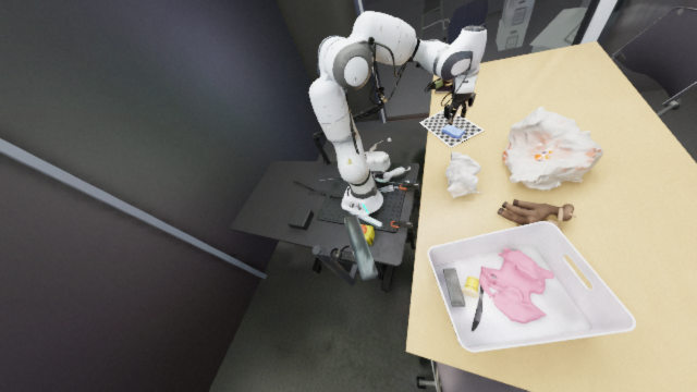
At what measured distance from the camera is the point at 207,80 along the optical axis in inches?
63.60

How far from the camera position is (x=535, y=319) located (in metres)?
0.638

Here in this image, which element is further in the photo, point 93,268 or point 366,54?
point 93,268

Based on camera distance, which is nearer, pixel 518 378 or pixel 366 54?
pixel 366 54

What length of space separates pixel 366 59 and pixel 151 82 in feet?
5.005

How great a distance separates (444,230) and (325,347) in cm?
140.8

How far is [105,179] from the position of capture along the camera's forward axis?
114.1 centimetres

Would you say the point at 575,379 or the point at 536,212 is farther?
the point at 536,212

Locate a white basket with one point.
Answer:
(565,318)

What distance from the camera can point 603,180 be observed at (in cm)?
81.6

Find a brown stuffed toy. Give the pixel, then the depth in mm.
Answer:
(520,216), 805 mm

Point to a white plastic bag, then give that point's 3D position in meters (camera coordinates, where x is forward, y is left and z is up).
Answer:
[542, 126], at (0.865, -0.796, 0.283)

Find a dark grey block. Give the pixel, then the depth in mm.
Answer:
(450, 282), 748 mm

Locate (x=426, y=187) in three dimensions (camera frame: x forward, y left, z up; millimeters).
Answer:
(1050, -387, 41)

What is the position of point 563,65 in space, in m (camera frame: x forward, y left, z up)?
(1.246, -1.269, 0.768)

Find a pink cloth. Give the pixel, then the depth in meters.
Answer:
(520,306), 0.654 meters

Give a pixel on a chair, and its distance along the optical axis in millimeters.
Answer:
[650, 49], 1109 millimeters

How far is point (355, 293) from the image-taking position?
5.955ft

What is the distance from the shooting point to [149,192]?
131.9 centimetres

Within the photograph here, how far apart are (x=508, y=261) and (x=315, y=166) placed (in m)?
1.171

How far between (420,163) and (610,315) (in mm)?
2033

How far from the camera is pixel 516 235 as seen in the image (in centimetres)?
70.5

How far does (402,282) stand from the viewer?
1.753 m
